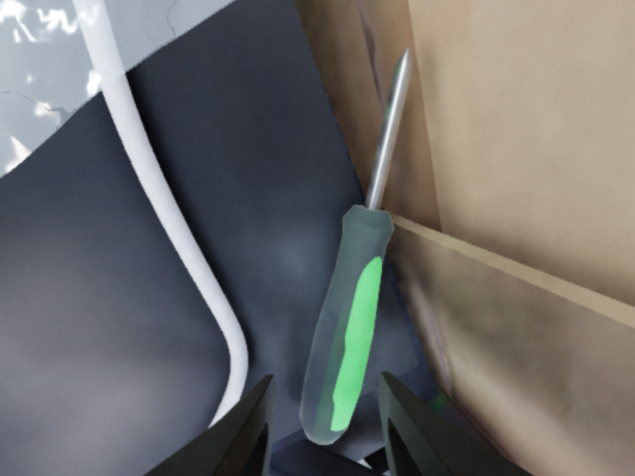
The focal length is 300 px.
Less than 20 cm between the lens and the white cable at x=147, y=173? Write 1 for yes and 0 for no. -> 1
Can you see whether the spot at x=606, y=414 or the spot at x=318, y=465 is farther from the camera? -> spot at x=318, y=465
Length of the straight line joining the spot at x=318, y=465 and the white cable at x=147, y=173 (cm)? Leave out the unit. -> 13.0
